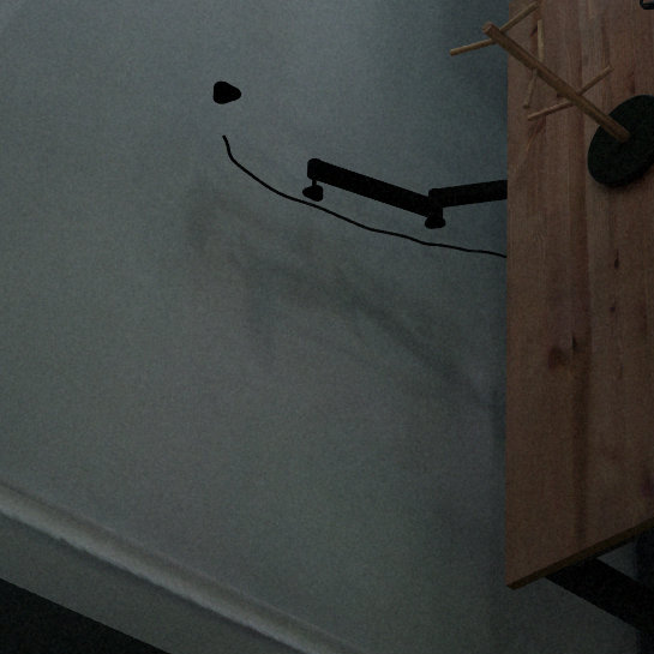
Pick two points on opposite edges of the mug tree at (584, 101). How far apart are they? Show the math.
Real span ≈ 32.8 cm
Opposite edges: (491, 21), (653, 162)
Span in the image = √((653 − 491)² + (162 − 21)²) = 215 px
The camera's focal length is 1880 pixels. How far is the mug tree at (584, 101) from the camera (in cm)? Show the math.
Depth = focal length × real span ÷ span in the image = 1880 × 32.8 ÷ 215 = 286.8 cm
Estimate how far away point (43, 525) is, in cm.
244.8
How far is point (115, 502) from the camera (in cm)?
256.7
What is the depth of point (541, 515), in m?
2.636
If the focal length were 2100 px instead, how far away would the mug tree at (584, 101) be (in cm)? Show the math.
Depth = focal length × real span ÷ span in the image = 2100 × 32.8 ÷ 215 = 320.4 cm
